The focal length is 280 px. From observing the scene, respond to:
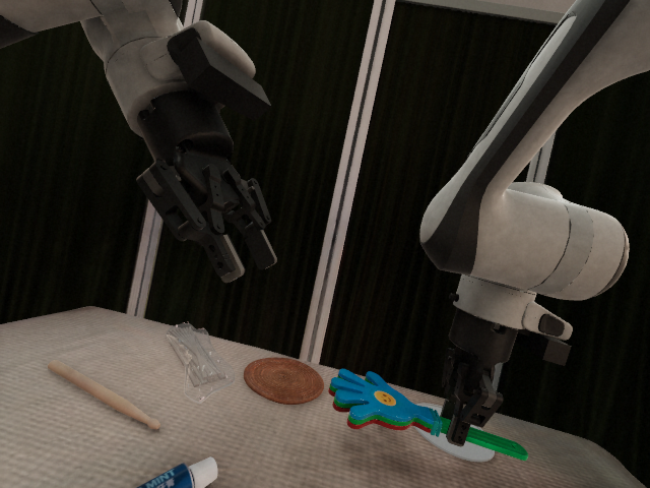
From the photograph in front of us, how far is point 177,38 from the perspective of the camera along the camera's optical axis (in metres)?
0.230

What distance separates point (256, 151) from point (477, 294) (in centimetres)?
69.9

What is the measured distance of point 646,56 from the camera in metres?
0.168

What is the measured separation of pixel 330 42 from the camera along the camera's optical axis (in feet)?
2.625

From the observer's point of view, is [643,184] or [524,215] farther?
[643,184]

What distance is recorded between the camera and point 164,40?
234mm

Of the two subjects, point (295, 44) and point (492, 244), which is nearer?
point (492, 244)

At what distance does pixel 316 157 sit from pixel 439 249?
60.1 cm

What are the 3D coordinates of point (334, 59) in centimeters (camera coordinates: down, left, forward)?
(-52.3, -2.7, 79.7)

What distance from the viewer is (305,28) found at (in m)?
0.807

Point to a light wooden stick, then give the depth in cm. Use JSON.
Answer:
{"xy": [123, 408], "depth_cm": 38.9}

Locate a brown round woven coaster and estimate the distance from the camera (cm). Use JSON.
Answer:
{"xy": [285, 385], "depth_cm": 53.8}

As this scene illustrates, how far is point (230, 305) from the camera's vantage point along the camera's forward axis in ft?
2.747

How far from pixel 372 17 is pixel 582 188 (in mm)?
707

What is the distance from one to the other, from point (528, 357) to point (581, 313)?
16.1 centimetres

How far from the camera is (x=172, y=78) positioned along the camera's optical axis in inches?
9.43

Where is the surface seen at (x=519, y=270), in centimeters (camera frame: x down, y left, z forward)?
(2.5, -18.2, 26.3)

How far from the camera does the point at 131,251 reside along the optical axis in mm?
840

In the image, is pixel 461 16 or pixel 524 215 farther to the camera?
pixel 461 16
